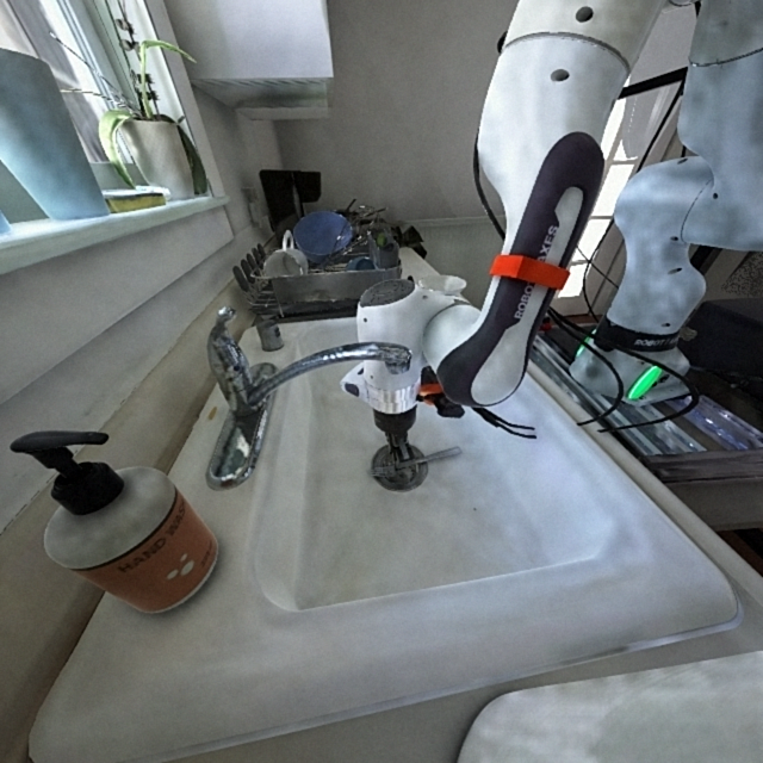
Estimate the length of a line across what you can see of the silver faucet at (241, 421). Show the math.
True size ≈ 15.3 cm
Opposite edges: (234, 487), (248, 367)
Size in pixels = sqrt((248 - 234)^2 + (487 - 367)^2) = 121 px
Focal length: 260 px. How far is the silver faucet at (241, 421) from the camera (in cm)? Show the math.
Depth = focal length * true size / size in pixels = 260 * 15.3 / 121 = 32.9 cm
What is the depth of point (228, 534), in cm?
27.3
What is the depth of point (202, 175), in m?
0.577
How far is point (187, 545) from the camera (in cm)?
21.1
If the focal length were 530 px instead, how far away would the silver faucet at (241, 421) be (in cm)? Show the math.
Depth = focal length * true size / size in pixels = 530 * 15.3 / 121 = 67.0 cm
